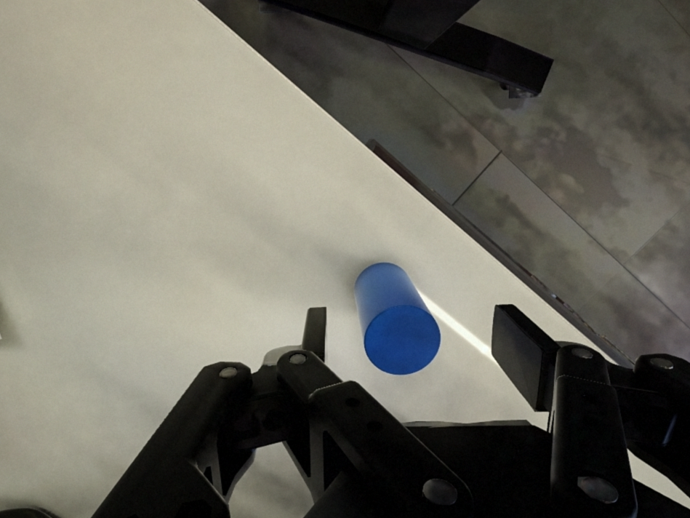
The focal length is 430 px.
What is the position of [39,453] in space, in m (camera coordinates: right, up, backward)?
(-0.175, -0.111, -0.243)

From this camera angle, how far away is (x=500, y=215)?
1097mm

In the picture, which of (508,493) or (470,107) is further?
(470,107)

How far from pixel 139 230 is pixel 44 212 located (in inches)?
1.80

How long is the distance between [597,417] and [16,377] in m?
0.271

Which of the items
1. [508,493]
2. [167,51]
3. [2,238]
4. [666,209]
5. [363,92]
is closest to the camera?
[508,493]

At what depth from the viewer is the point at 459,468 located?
0.084 metres

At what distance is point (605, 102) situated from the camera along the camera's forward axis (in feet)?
3.379

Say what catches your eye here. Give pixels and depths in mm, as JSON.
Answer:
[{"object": "blue cylinder", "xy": [390, 296], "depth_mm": 173}]

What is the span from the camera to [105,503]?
73mm

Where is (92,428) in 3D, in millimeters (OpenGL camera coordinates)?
(-142, -96, -239)

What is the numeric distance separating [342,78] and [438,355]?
0.895m

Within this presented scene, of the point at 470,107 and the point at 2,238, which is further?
the point at 470,107

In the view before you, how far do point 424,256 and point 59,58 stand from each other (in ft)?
0.630

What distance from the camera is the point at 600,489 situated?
2.73 inches

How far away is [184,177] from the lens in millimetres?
203

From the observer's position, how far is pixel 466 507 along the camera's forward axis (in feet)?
0.221

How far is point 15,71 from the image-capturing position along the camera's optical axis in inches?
7.37
